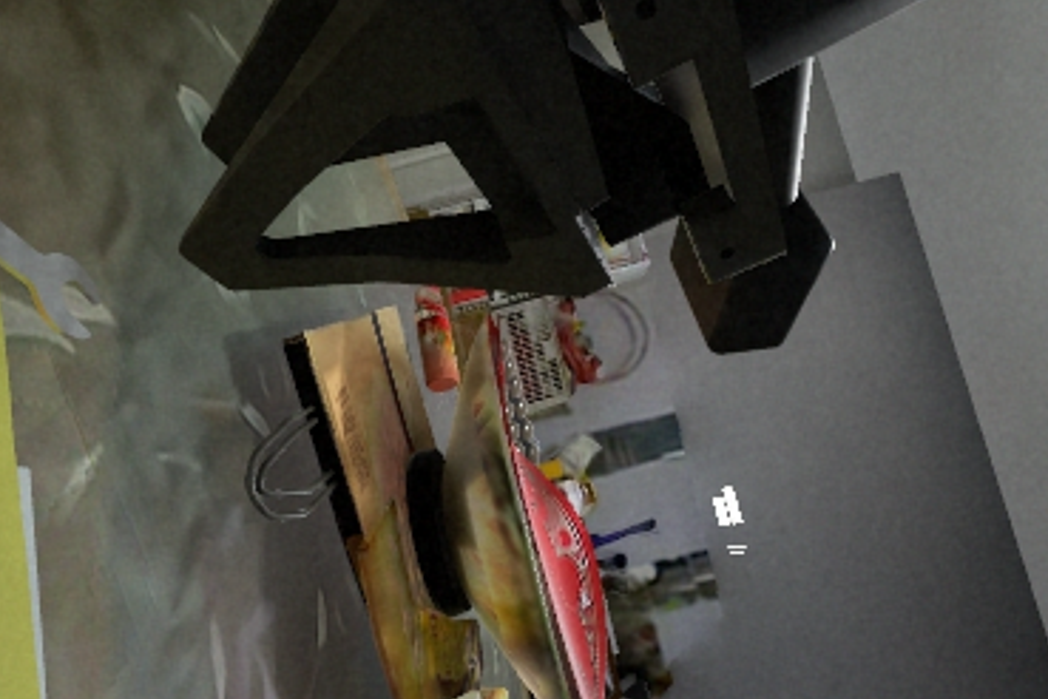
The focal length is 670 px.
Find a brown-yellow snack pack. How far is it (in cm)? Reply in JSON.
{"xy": [444, 663], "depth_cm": 43.6}
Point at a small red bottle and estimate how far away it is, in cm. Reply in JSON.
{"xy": [447, 367], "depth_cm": 71.8}
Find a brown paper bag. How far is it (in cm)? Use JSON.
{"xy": [328, 367], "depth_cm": 37.4}
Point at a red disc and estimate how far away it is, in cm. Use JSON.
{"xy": [566, 527], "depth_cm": 62.4}
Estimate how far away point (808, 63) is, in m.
0.135
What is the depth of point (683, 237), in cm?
19.5
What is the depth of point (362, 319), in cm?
47.3
